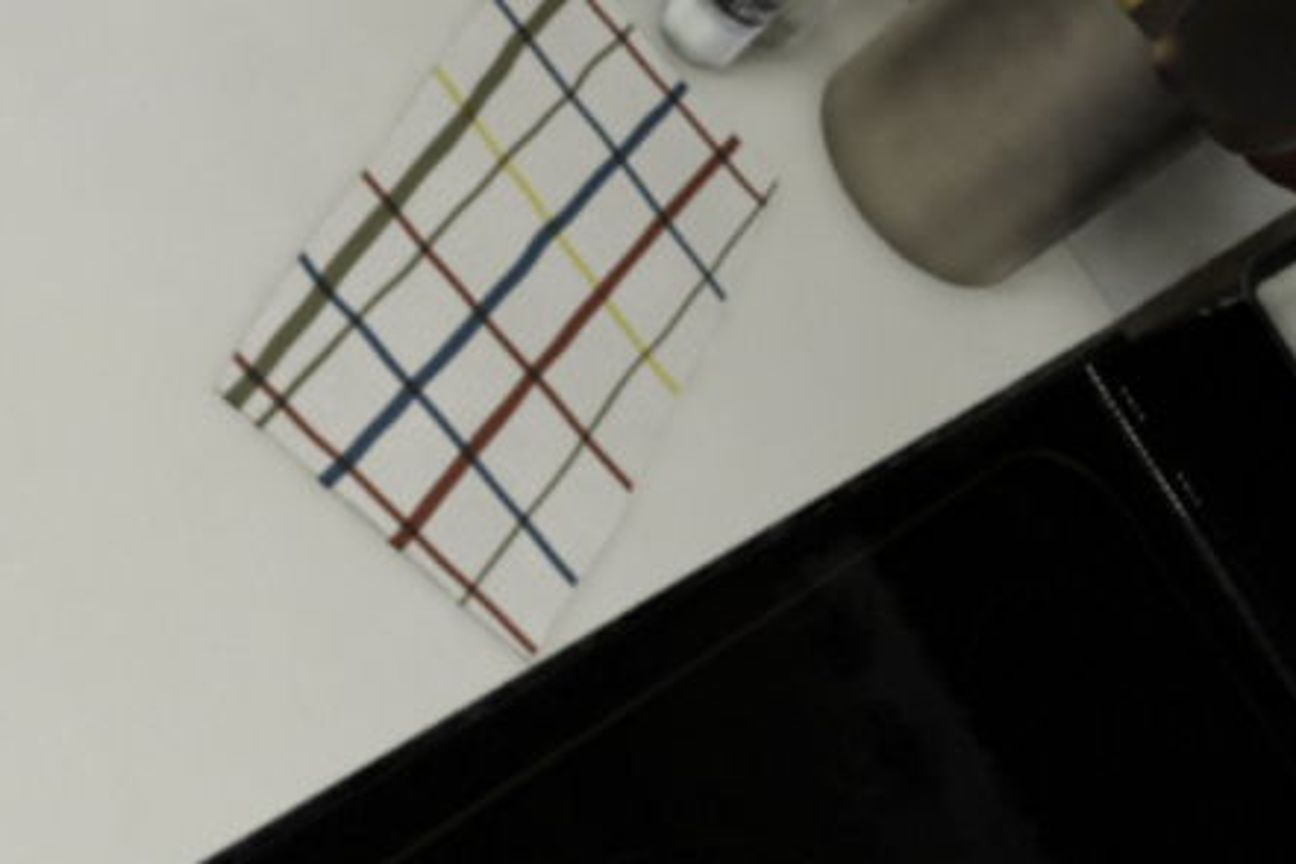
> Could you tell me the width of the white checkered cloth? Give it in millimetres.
Roughly 143 mm.
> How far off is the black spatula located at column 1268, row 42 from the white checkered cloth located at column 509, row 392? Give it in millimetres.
It comes to 294 mm.
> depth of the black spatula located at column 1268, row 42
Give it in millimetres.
Close to 658 mm.
